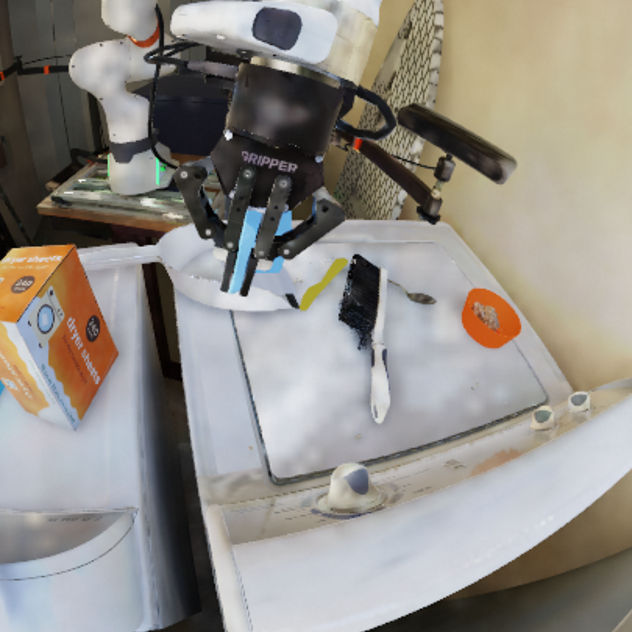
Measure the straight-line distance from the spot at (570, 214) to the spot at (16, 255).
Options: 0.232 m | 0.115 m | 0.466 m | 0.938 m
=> 0.938 m
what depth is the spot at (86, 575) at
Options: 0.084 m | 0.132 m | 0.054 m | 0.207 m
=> 0.207 m
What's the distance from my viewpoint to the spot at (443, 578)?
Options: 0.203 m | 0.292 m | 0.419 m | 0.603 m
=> 0.203 m
